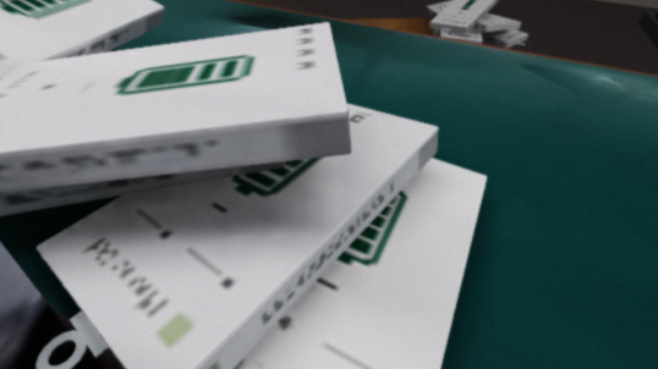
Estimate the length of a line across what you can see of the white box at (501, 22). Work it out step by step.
True size ≈ 8.4 cm
Opposite edges: (476, 22), (520, 22)
Apparent size = 520 − 476 = 44 px
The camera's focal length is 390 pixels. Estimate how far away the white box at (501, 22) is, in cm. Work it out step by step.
Distance = focal length × true size / apparent size = 390 × 8.4 / 44 = 74.5 cm
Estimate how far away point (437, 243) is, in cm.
14.1
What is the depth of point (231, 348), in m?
0.096
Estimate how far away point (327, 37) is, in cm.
14.2
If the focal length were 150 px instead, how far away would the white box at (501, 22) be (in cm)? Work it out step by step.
Distance = focal length × true size / apparent size = 150 × 8.4 / 44 = 28.6 cm
